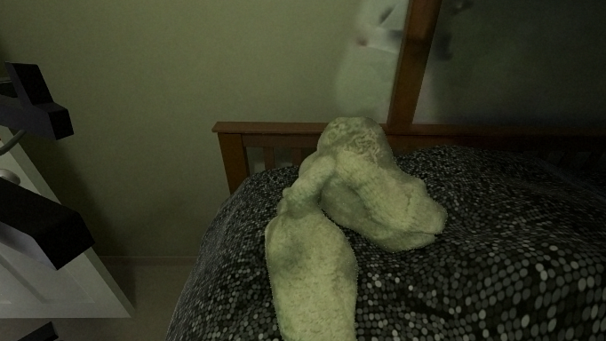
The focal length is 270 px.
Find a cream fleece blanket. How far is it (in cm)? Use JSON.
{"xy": [306, 306], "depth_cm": 49.5}
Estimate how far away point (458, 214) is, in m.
0.694
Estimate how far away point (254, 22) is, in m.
0.851
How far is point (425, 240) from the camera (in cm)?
61.8
